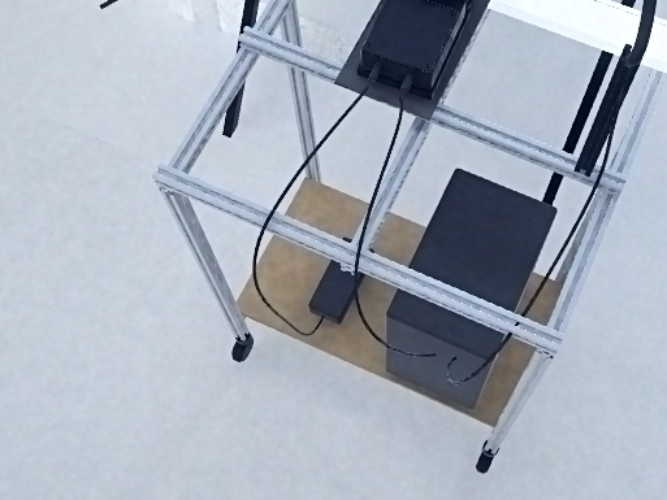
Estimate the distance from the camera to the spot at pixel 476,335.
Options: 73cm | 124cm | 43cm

124cm

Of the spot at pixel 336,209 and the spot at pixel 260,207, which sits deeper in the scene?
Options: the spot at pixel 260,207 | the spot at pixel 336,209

the spot at pixel 336,209

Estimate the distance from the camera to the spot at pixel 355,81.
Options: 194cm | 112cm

112cm

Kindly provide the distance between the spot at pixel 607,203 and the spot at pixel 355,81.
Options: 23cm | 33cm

33cm

